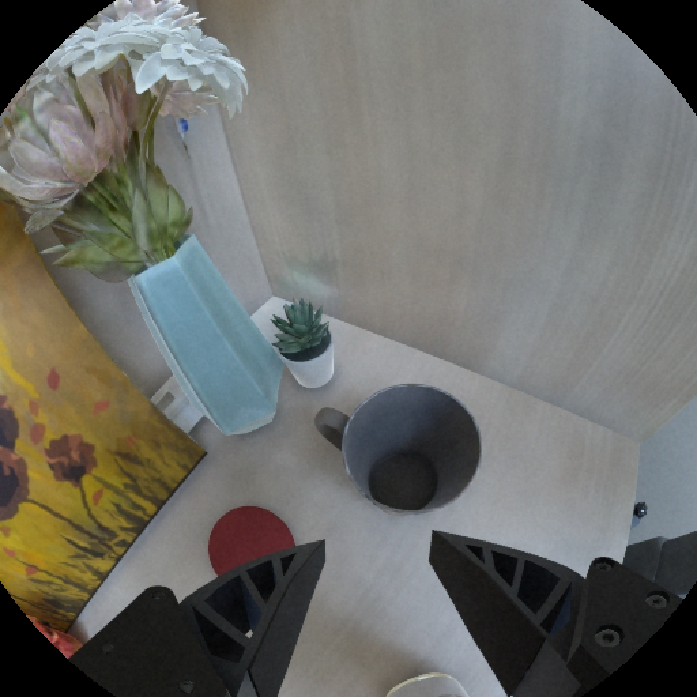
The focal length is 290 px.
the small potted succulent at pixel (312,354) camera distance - 282 millimeters
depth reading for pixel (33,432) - 122 millimeters
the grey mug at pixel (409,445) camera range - 250 millimeters
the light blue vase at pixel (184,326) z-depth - 179 millimeters
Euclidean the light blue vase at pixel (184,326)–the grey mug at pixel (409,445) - 212 millimeters
